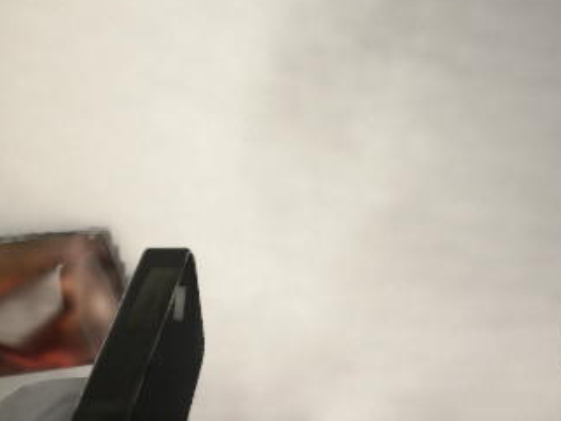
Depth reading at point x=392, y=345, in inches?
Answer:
11.4 inches
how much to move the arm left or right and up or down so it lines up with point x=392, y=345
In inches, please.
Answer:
0.1 inches to the right, then 4.2 inches down
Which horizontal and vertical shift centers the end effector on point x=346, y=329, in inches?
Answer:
0.5 inches to the left, then 3.8 inches down
